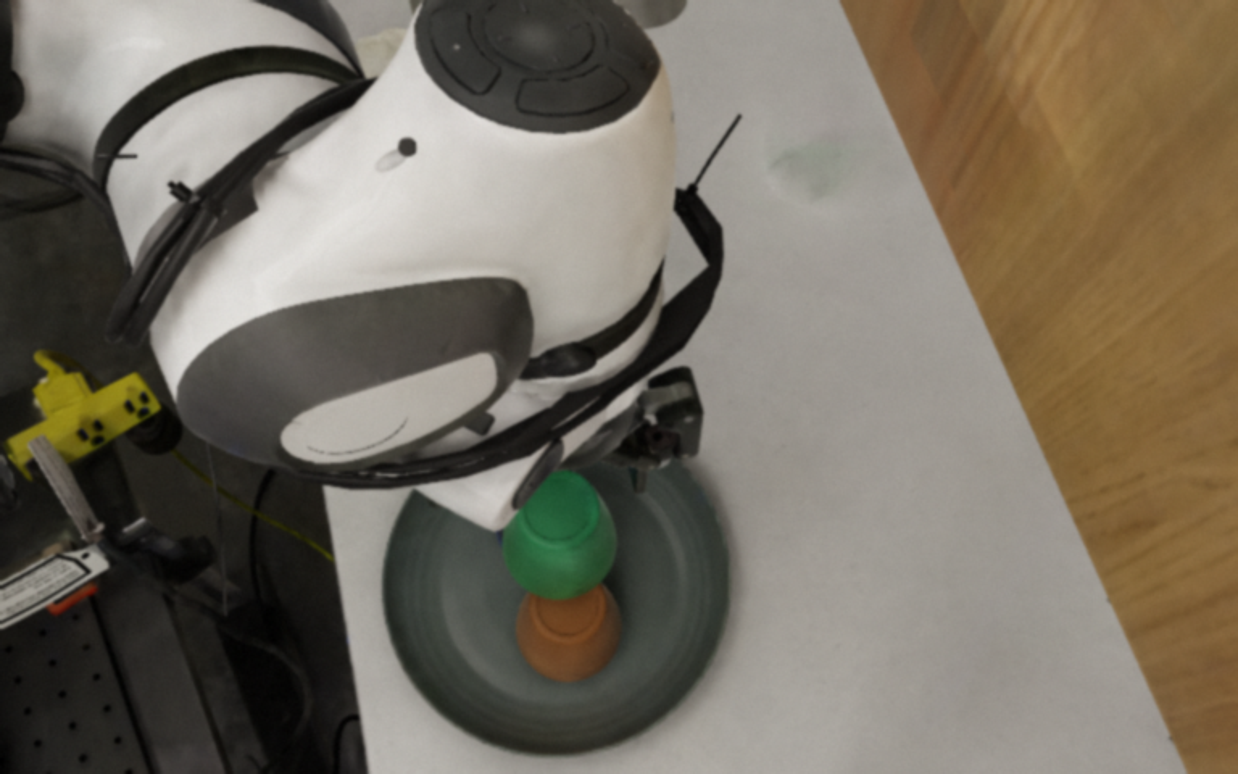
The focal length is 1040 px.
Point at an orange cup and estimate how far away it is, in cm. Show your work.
Pixel: (545, 640)
Edge pixels: (517, 641), (622, 627)
Apparent size = √((622 - 517)² + (641 - 627)²) = 106 px
Actual size ≈ 7.5 cm
Distance from the camera = focal length × actual size / apparent size = 1040 × 7.5 / 106 = 73.6 cm
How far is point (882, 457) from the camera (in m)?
0.827
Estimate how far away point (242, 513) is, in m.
1.675
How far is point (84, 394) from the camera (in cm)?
82.9
